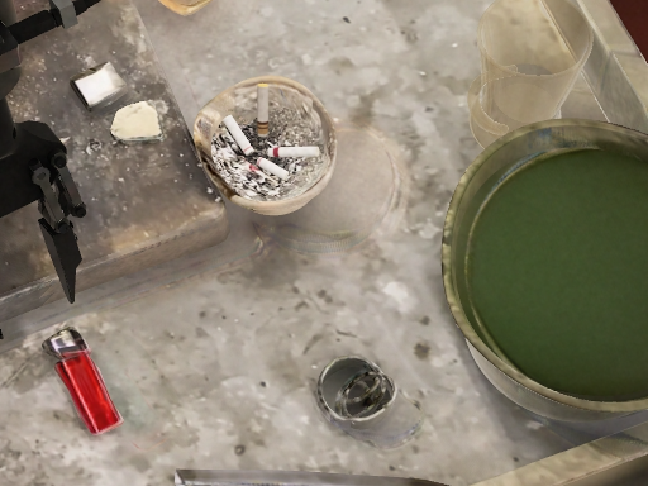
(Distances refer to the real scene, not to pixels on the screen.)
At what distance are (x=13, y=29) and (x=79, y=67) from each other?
324mm

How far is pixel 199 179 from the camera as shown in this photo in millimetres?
1645

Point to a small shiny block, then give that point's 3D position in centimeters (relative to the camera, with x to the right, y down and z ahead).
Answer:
(86, 87), at (-15.1, -9.9, 166.6)

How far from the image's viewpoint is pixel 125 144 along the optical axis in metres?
1.66

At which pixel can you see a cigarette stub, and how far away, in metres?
(263, 90), 1.665 metres

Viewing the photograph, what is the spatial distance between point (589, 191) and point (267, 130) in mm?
215

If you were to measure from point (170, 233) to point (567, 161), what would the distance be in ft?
0.82

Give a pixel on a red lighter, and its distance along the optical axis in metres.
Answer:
(84, 370), 1.600 metres

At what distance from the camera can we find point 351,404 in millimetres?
1605

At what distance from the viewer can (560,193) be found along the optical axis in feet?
5.27

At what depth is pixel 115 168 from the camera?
64.92 inches

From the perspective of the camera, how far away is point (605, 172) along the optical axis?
161.7 centimetres

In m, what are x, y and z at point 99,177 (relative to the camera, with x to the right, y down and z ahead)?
(-0.142, -0.041, 1.646)

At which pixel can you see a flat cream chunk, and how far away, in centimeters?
[138,125], 165.8 centimeters

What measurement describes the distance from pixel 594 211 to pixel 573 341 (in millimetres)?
91

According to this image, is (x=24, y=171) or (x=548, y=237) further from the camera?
(x=548, y=237)

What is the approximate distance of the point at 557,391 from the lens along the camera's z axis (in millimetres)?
1546

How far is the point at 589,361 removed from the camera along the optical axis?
155.1 centimetres

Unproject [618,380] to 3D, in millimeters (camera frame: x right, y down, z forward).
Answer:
(174, 81, 1546)

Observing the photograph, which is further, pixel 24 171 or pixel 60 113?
pixel 60 113
